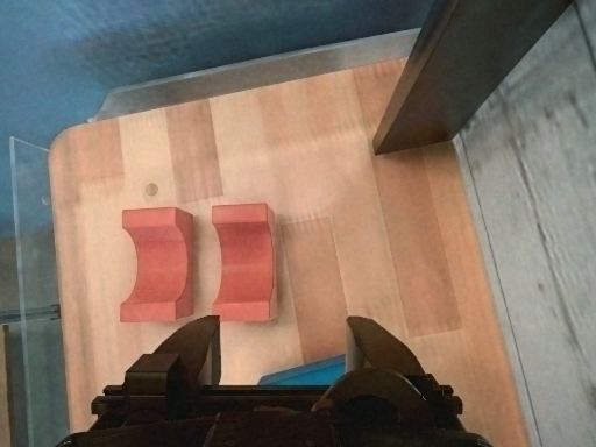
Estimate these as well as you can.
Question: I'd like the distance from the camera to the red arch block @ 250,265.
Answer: 22 centimetres

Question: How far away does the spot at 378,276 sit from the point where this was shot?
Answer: 23 centimetres

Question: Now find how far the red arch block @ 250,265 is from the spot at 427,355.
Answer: 11 centimetres

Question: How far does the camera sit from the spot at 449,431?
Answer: 9 centimetres

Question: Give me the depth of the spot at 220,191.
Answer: 24 centimetres

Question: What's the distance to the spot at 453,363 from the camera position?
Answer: 22 centimetres

